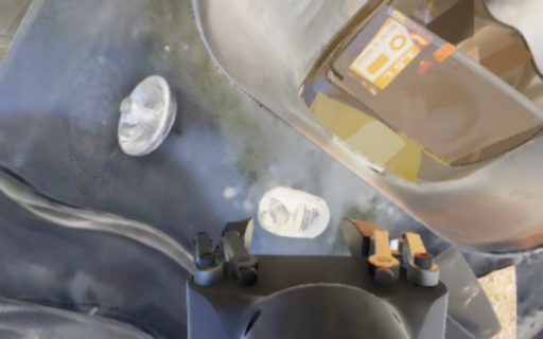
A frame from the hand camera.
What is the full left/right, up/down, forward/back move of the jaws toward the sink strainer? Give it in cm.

11.4 cm to the left; 6.5 cm up; 0.8 cm forward

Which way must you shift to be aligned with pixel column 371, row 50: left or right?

right

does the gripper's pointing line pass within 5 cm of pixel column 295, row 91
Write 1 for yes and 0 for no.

0

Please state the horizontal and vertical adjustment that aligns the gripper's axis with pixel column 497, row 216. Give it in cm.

22.2 cm to the right; 2.8 cm down

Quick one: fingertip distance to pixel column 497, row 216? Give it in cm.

25.3 cm

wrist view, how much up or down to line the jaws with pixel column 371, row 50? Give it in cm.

14.6 cm up

